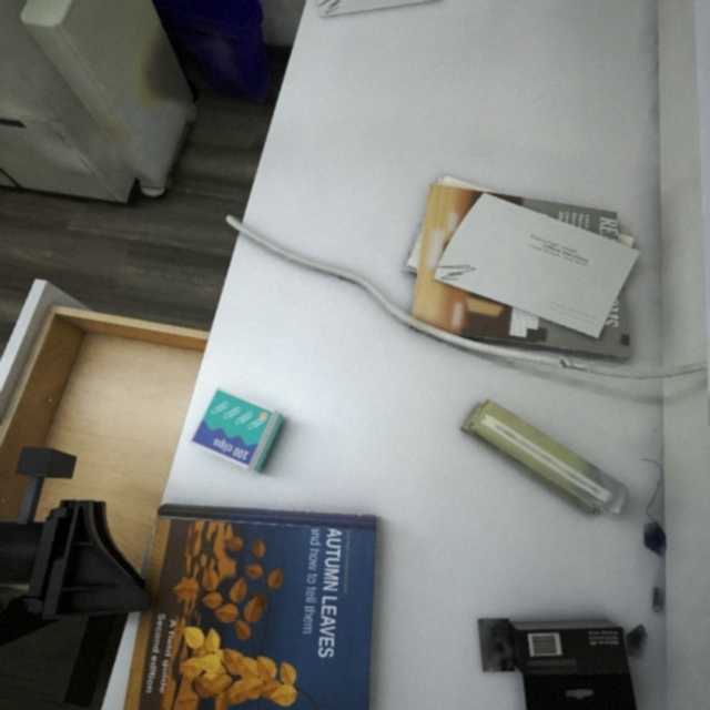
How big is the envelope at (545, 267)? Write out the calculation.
Physical span: about 21.9 cm
Opposite edges: (454, 234), (617, 294)
Span in the image = sqrt((617 - 454)^2 + (294 - 234)^2) = 174 px
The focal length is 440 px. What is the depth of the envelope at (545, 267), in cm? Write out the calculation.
Depth = focal length * physical span / span in the image = 440 * 21.9 / 174 = 55.4 cm
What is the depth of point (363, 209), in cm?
62.8
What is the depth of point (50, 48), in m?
1.111
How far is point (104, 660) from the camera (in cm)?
123.0
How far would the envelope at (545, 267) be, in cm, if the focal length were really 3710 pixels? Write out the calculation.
Depth = focal length * physical span / span in the image = 3710 * 21.9 / 174 = 466.9 cm
